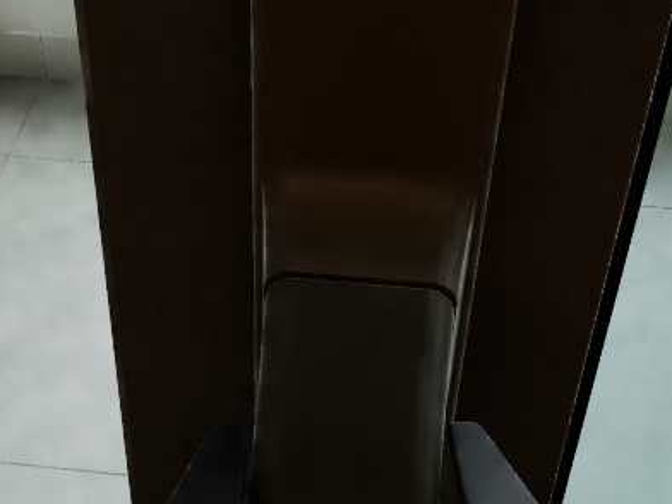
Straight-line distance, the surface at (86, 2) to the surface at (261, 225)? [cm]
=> 3.8cm.
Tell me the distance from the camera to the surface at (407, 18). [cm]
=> 13.2cm.
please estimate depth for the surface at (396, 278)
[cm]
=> 14.1cm.
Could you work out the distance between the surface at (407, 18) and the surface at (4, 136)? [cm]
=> 189.7cm.
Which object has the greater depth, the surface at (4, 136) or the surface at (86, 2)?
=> The surface at (4, 136).
